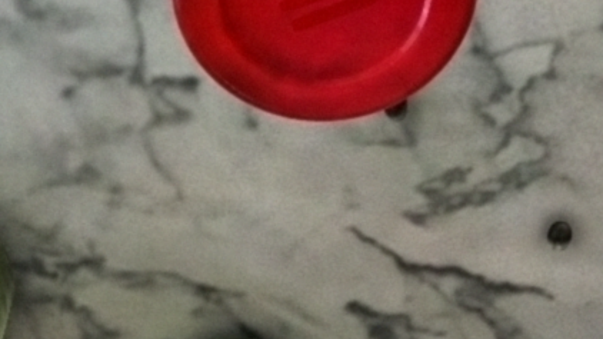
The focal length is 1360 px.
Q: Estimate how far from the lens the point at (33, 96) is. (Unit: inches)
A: 17.6 inches
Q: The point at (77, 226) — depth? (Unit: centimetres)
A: 47.5 centimetres
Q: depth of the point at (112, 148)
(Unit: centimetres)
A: 45.7 centimetres
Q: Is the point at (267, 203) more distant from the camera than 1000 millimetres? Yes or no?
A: no
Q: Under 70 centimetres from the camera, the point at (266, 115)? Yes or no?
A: yes
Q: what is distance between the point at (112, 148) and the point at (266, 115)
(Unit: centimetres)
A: 5.4 centimetres
